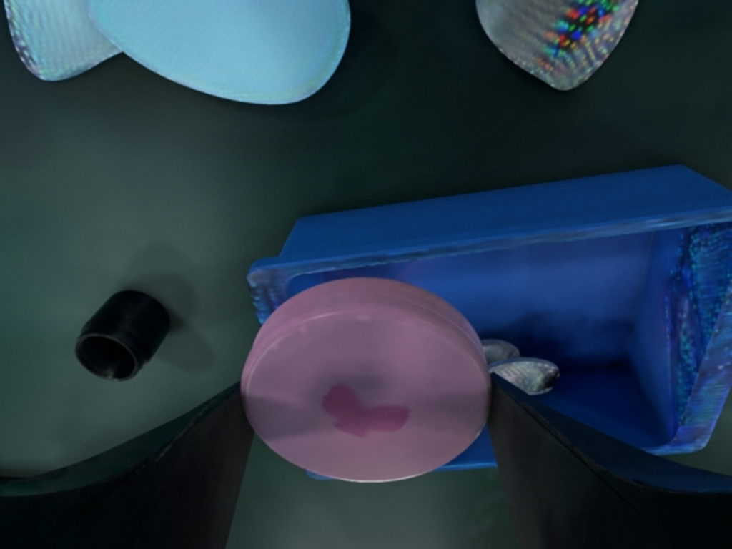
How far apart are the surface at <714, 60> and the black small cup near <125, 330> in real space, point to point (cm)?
28.9 centimeters.
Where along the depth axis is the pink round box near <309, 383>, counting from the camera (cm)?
12.9 centimeters.
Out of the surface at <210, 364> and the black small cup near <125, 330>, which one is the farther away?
The surface at <210, 364>.
